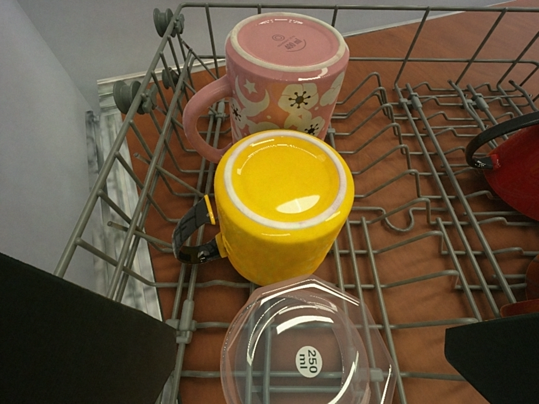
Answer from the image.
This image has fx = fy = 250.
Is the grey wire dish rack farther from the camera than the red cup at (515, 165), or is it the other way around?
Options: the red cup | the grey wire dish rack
the red cup
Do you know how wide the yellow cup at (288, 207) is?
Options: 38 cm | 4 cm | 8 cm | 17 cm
8 cm
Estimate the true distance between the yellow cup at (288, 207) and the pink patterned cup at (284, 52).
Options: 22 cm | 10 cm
10 cm
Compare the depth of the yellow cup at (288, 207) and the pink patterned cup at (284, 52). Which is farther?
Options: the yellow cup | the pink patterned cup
the pink patterned cup
